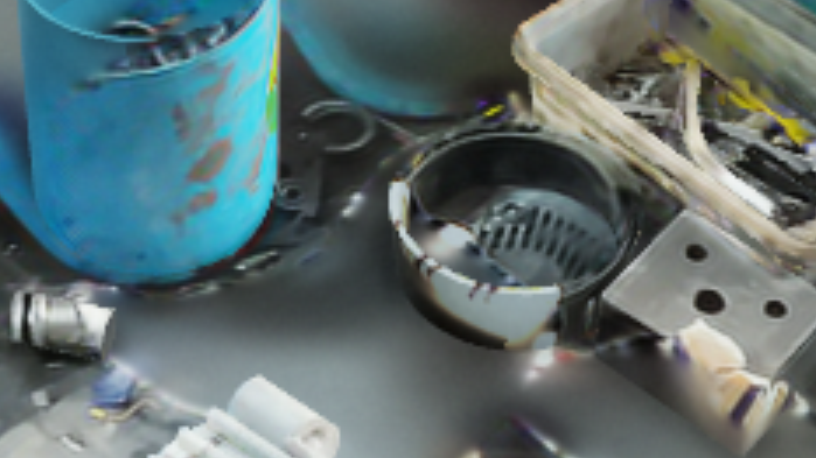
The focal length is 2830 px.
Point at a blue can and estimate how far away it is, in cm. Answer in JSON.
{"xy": [138, 22], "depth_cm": 114.9}
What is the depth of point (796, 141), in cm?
114.3
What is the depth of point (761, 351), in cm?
104.4
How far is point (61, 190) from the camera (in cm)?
113.7
